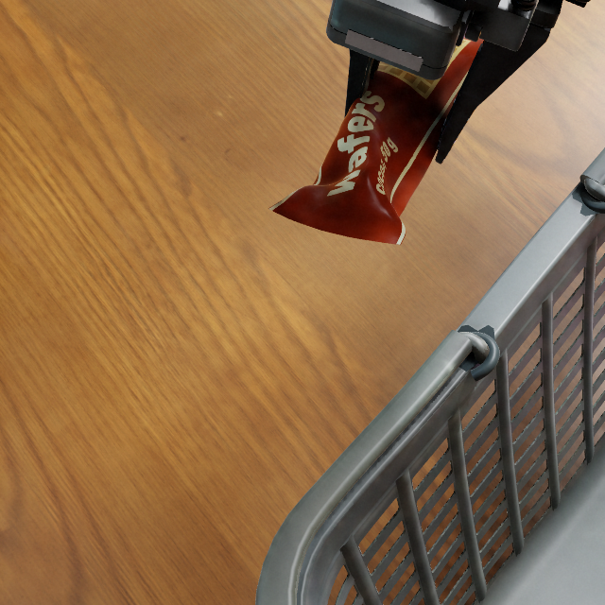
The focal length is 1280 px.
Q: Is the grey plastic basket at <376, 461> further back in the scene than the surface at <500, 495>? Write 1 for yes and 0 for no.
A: 0
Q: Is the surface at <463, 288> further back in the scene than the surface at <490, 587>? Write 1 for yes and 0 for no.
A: 1
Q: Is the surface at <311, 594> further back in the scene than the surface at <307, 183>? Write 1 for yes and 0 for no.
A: 0
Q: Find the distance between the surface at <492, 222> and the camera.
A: roughly 90.3 centimetres
